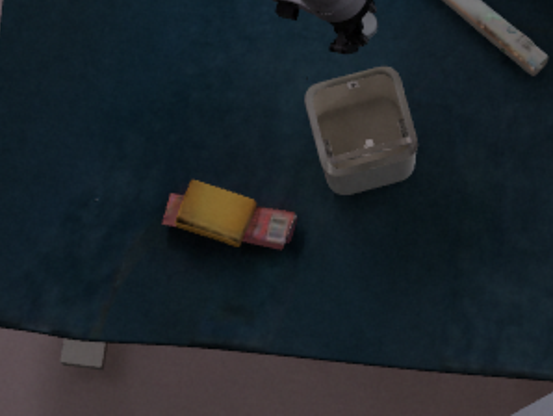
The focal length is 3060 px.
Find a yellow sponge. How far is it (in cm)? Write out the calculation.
Position in the image: (206, 207)
Endpoints: (181, 202), (248, 224)
Span in the image = √((248 − 181)² + (224 − 202)²) = 71 px
Actual span ≈ 10.1 cm
Distance = focal length × actual span / span in the image = 3060 × 10.1 / 71 = 435.3 cm
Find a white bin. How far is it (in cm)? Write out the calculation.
Position in the image: (373, 112)
Endpoints: (315, 143), (411, 118)
Span in the image = √((411 − 315)² + (143 − 118)²) = 99 px
Actual span ≈ 14.0 cm
Distance = focal length × actual span / span in the image = 3060 × 14.0 / 99 = 432.7 cm
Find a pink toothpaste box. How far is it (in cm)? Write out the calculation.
Position in the image: (266, 227)
Endpoints: (248, 222), (292, 232)
Span in the image = √((292 − 248)² + (232 − 222)²) = 45 px
Actual span ≈ 6.5 cm
Distance = focal length × actual span / span in the image = 3060 × 6.5 / 45 = 442.0 cm
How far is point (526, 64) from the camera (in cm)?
448.0
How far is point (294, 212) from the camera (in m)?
4.421
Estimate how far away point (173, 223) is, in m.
4.417
